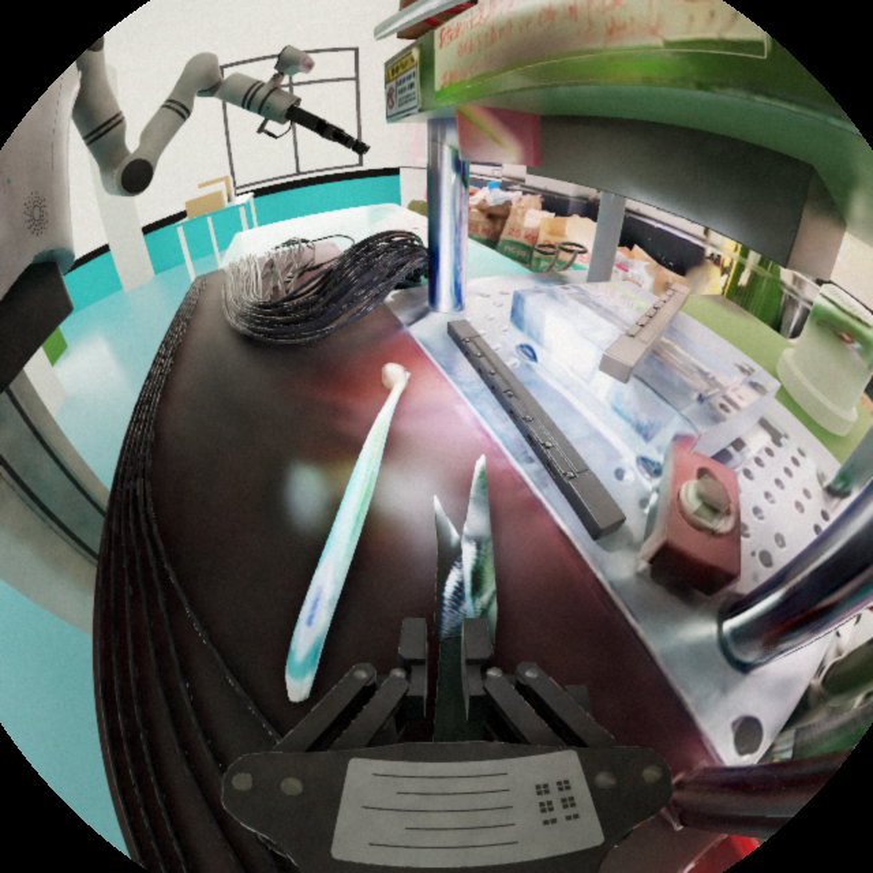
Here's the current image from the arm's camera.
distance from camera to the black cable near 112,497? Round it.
About 0.16m.
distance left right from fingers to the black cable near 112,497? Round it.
From here, 0.21m left.
